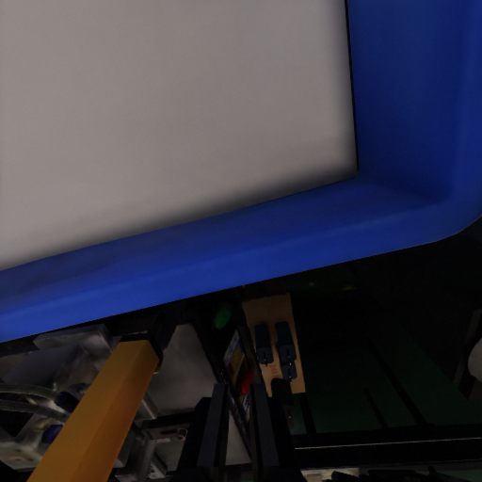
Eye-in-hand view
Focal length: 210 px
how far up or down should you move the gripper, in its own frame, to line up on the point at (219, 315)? down 3.6 cm
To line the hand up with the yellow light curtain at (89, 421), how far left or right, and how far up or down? left 9.8 cm and down 4.2 cm
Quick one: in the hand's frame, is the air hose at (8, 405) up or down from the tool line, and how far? down 6.9 cm
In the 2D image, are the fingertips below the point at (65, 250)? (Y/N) Y
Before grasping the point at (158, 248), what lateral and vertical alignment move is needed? left 5.6 cm and up 7.1 cm
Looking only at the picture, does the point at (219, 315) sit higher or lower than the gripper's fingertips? higher
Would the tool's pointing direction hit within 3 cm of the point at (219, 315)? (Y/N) N
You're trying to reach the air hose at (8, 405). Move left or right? left
